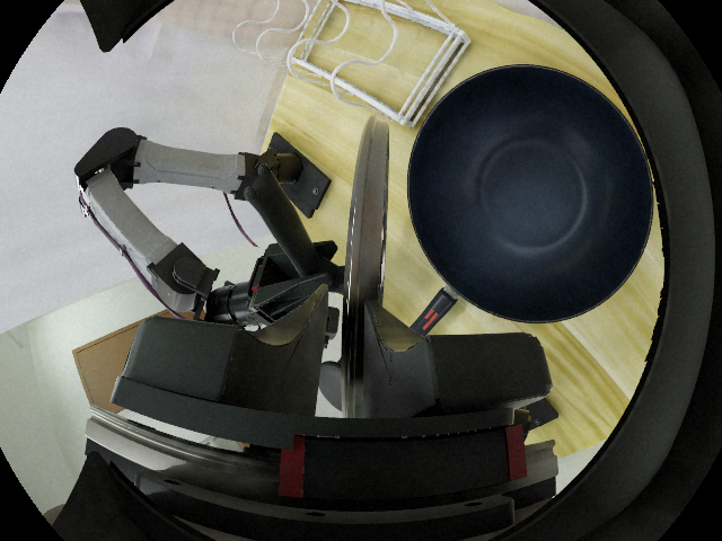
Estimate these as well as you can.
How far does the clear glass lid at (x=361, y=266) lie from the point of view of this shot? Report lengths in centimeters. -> approx. 12.0 centimeters
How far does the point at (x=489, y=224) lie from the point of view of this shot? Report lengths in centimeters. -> approx. 37.2 centimeters
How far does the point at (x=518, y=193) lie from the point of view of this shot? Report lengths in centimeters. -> approx. 33.2 centimeters
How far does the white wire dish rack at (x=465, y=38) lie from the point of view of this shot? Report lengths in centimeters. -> approx. 27.5 centimeters
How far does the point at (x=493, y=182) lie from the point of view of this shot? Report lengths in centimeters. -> approx. 34.9 centimeters
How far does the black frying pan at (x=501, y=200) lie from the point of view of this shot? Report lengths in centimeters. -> approx. 35.0 centimeters
